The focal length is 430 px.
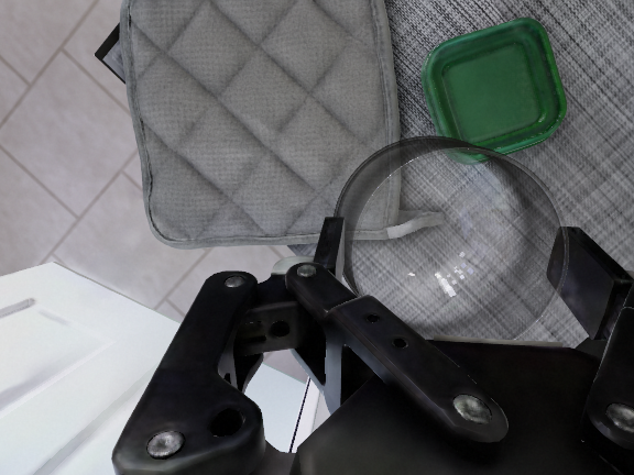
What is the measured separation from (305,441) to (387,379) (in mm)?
19

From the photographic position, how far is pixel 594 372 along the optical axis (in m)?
0.09

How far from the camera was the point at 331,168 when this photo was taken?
343mm

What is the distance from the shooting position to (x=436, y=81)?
30.3 centimetres

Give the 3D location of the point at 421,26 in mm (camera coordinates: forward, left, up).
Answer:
(330, -80, 163)

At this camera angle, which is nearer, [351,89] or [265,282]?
[265,282]

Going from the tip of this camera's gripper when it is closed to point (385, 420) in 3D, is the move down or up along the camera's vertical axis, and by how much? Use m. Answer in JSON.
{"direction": "down", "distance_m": 0.034}

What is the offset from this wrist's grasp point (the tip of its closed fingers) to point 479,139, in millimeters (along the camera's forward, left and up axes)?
(140, -68, 70)

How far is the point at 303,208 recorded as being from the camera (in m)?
0.35

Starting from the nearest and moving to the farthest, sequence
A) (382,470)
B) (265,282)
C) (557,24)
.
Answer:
(382,470) → (265,282) → (557,24)

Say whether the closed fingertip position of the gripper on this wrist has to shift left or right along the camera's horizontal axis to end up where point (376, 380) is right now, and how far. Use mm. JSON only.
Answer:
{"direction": "left", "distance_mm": 37}

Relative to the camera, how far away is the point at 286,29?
33.2 centimetres

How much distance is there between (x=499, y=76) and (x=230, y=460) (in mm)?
309

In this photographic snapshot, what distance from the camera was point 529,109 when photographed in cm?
30.1

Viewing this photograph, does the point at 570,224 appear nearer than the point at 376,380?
No

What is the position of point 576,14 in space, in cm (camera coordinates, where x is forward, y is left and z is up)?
(31.7, -19.5, 16.8)

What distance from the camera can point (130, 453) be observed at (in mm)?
69

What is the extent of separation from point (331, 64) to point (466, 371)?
11.58 inches

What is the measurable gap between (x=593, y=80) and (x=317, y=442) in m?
0.36

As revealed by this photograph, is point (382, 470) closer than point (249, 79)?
Yes

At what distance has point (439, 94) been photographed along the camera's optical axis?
11.98 inches

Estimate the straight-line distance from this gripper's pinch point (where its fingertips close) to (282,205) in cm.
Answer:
20.1

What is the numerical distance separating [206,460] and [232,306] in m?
0.04

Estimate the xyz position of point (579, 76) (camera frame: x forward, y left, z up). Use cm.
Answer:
(32.3, -20.2, 12.4)

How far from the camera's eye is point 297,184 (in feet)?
1.15

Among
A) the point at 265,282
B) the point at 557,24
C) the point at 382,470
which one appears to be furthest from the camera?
the point at 557,24

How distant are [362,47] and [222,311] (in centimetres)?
28.4
